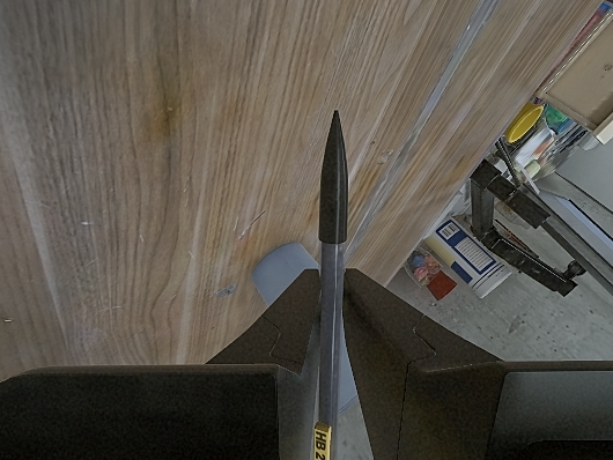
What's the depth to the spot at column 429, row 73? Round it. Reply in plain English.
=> The spot at column 429, row 73 sits about 0.36m away.
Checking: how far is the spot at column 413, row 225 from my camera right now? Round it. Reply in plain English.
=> Its depth is about 0.69m.
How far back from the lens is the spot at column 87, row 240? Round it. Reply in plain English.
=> That's 0.26m.
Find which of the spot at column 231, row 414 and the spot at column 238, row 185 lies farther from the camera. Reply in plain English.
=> Looks like the spot at column 238, row 185.
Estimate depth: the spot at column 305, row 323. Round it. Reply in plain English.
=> It's 0.07m away.
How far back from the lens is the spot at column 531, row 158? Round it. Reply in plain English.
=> Roughly 1.10m from the viewpoint.
